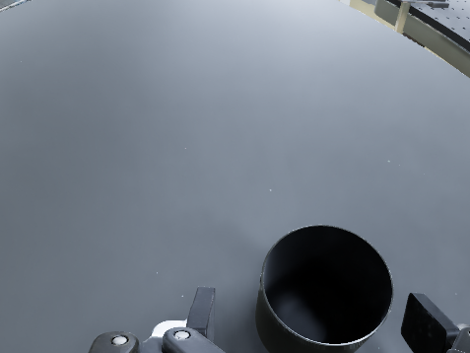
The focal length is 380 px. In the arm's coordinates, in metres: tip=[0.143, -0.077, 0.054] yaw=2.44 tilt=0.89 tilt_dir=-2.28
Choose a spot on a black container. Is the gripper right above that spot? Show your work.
Black container: at (323, 282)
Spot straight below the gripper: (301, 313)
Error right in the image ≈ 0.010 m
Error up in the image ≈ 0.013 m
Image right, in the arm's axes = (cos(yaw), sin(yaw)) = (cos(2.44), sin(2.44)) = (-0.764, 0.645)
Image up, in the arm's axes = (-sin(yaw), cos(yaw)) = (-0.645, -0.764)
Move = error right × image right + error up × image up = 0.010 × (-0.764, 0.645) + 0.013 × (-0.645, -0.764) = (-0.016, -0.003) m
Target = tip + move = (0.143, -0.077) + (-0.016, -0.003) = (0.127, -0.080) m
Length of the move = √((-0.016)² + (-0.003)²) = 0.016 m
Lined up (within 0.02 m)? 0.016 < 0.02, so yes
